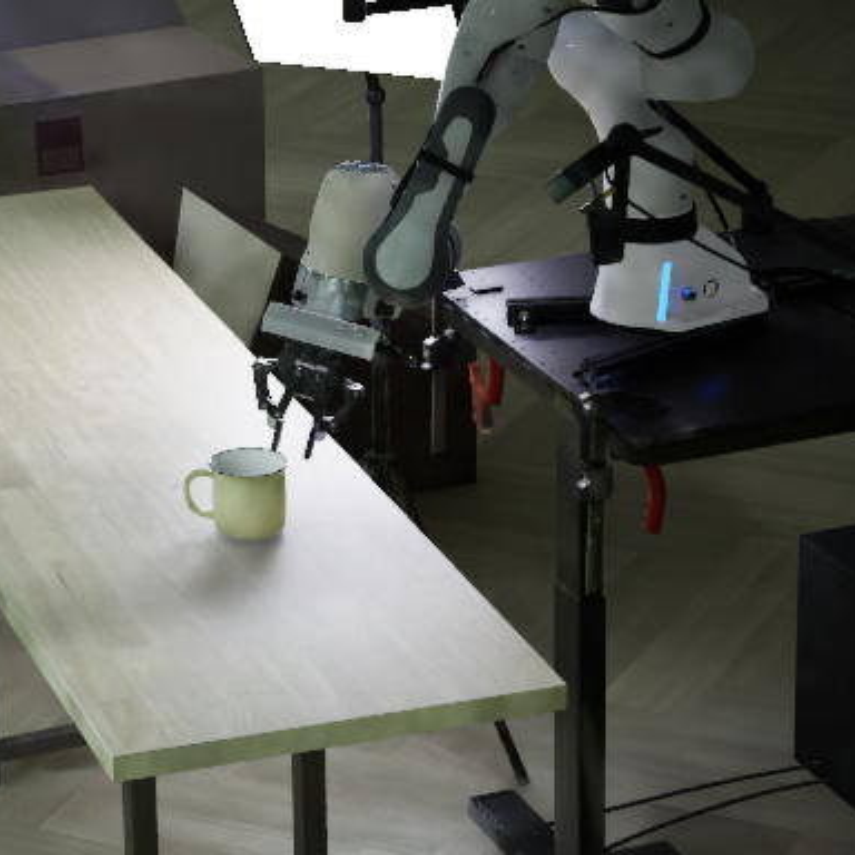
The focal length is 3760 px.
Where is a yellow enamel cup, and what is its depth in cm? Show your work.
Pixel: (254, 510)
Opposite edges: (185, 494), (287, 494)
Apparent size = 287 − 185 = 102 px
Real size ≈ 12.4 cm
Depth = focal length × real size / apparent size = 3760 × 12.4 / 102 = 457.1 cm
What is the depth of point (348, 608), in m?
4.276
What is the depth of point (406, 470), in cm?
642.5
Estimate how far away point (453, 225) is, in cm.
436.7
